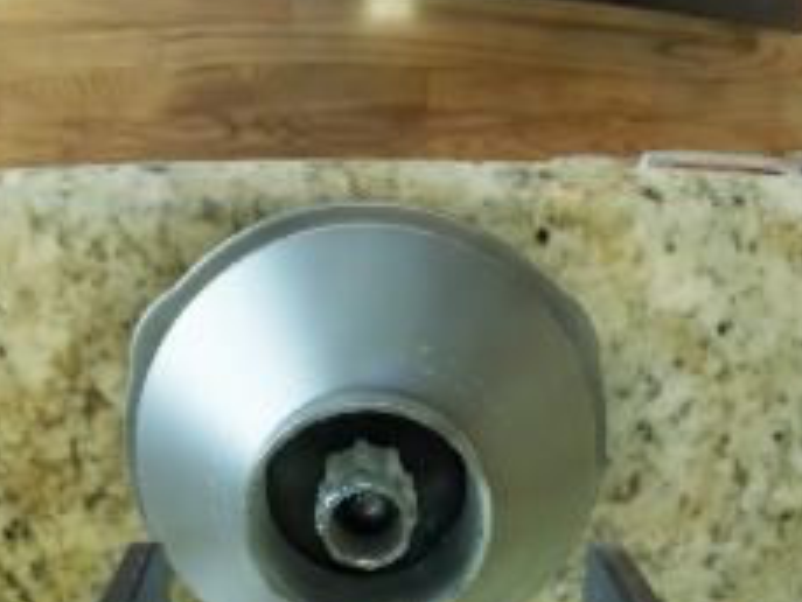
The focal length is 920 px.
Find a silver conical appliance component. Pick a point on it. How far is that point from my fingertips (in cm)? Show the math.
Where the fingertips would meet: pixel (378, 570), depth ≈ 17.2 cm
Silver conical appliance component: pixel (425, 390), depth ≈ 20.6 cm
Forward = object depth - fingertip depth = 20.6 - 17.2 = 3.4 cm
Right of the fingertips ≈ 1.1 cm
Down from the fingertips ≈ -3.4 cm
Total distance = sqrt(forward^2 + right^2 + down^2) = sqrt(3.4^2 + 1.1^2 + (-3.4)^2) = 4.9 cm
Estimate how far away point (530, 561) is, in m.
0.236
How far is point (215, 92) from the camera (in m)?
1.132
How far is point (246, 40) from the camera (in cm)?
111.8
